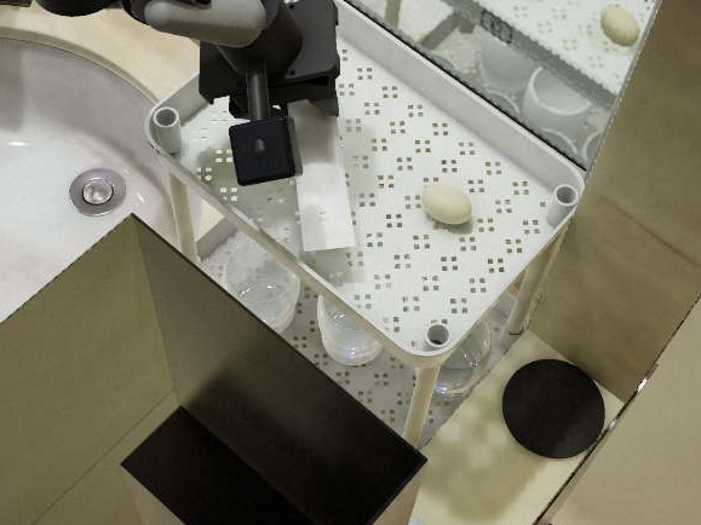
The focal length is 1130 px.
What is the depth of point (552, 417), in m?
0.985
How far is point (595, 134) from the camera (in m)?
0.912
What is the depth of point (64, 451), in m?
0.354
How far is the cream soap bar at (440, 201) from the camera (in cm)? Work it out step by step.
Actual size ≈ 4.1 cm
Opposite edges: (421, 195), (472, 212)
Size in the image = √((472 - 421)² + (212 - 195)²) = 54 px
Depth = focal length × actual size / size in the image = 1130 × 4.1 / 54 = 85.8 cm
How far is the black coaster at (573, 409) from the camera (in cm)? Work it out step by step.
Actual size ≈ 9.1 cm
Opposite edges: (502, 408), (605, 408)
Size in the image = 605 - 502 = 103 px
Depth = focal length × actual size / size in the image = 1130 × 9.1 / 103 = 99.8 cm
